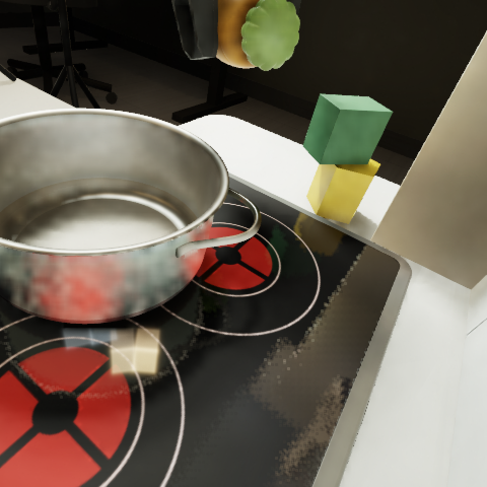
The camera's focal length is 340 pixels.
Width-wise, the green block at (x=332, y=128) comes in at 46 mm.
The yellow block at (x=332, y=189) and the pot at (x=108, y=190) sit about 151 mm from each other.
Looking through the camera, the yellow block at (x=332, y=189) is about 231 mm away.
